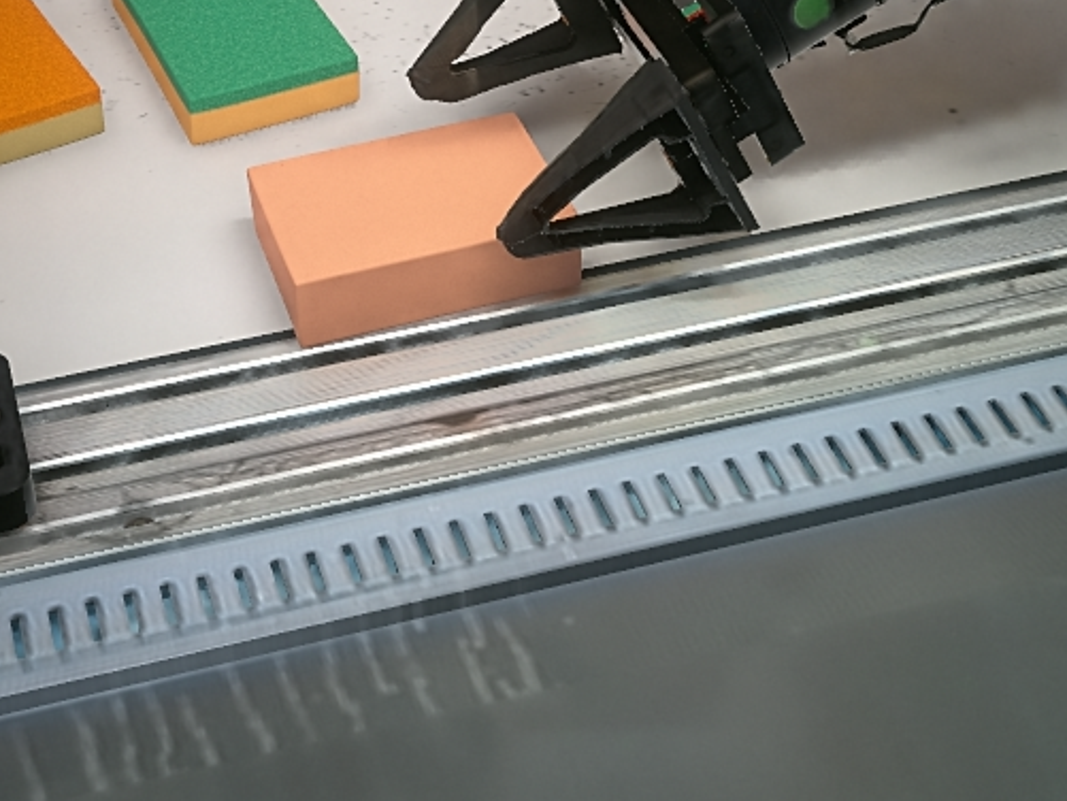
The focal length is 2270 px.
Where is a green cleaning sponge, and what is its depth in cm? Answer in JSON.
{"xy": [233, 28], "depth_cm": 88.2}
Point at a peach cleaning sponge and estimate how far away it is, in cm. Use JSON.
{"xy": [329, 211], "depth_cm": 76.7}
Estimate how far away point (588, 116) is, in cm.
85.9
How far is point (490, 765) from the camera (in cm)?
61.6
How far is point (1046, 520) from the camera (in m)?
0.680
